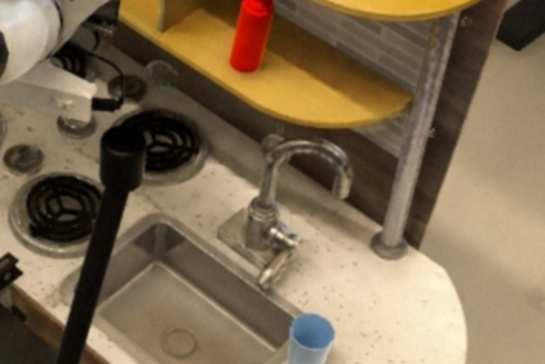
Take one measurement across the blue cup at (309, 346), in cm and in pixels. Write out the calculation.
Real size ≈ 4.2 cm
Endpoints: (289, 342), (327, 351)
Apparent size = √((327 - 289)² + (351 - 342)²) = 39 px
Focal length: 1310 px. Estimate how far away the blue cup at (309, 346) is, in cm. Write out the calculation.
Depth = focal length · real size / apparent size = 1310 · 4.2 / 39 = 141.1 cm
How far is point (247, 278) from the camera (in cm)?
154.1
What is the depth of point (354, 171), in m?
1.589
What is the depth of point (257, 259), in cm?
154.5
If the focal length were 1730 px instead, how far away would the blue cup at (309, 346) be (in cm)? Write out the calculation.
Depth = focal length · real size / apparent size = 1730 · 4.2 / 39 = 186.3 cm
